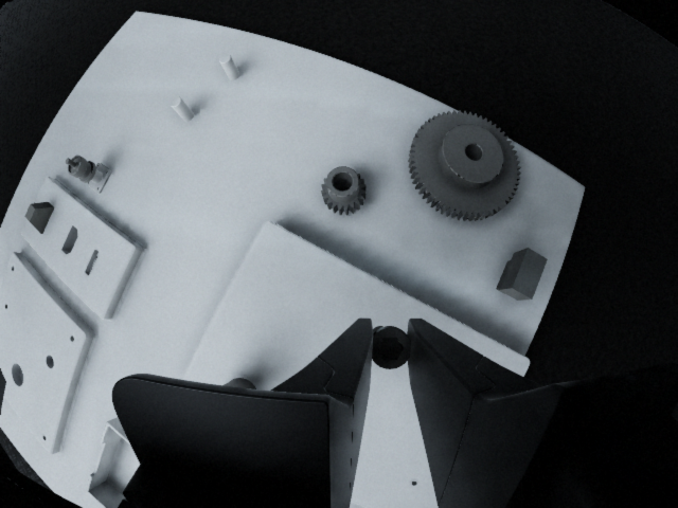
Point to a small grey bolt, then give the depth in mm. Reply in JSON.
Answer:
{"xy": [396, 356], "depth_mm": 101}

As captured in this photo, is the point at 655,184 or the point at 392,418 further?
the point at 655,184

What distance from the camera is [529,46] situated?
197 mm

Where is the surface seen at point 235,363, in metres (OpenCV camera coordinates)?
(-0.050, 0.053, 0.154)

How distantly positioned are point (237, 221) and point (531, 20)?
0.270 m

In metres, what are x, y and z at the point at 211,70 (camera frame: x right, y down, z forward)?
(-0.086, -0.124, 0.198)

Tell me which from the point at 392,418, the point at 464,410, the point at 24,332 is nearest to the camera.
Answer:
the point at 464,410

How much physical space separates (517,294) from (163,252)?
7.40 inches

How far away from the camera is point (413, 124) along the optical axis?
0.183 metres

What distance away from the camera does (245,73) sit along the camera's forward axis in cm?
19.5

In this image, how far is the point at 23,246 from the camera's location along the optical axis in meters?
0.188

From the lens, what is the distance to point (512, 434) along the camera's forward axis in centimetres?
4.0

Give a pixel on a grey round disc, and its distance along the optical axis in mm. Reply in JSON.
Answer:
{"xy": [473, 158], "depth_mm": 170}

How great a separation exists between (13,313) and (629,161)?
46.5 centimetres

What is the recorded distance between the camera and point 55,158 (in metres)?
0.198

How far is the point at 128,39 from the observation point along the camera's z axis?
21.2cm

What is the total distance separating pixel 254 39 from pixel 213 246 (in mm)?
145

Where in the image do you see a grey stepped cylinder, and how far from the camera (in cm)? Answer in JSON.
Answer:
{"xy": [79, 164], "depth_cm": 16.4}

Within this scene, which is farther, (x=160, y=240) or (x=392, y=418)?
(x=160, y=240)

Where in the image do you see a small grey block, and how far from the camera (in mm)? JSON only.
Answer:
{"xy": [520, 285], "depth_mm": 140}

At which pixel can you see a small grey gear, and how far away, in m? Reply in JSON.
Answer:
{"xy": [357, 193], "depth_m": 0.164}

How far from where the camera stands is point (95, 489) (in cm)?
14.5
